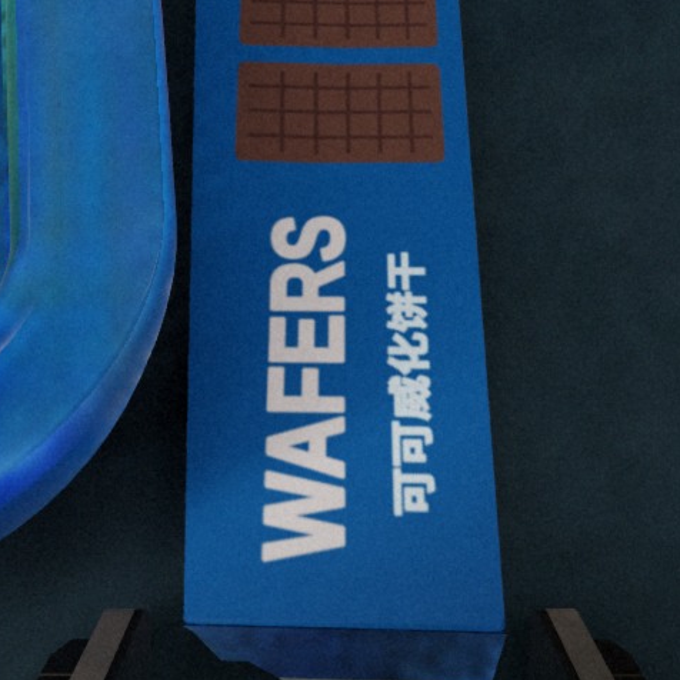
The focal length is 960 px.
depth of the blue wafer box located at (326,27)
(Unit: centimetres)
17.7 cm
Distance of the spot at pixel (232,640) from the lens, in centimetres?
13.4 cm
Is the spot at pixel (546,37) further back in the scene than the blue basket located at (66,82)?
yes
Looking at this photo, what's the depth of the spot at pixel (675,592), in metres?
0.186 m
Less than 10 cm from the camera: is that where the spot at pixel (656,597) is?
no
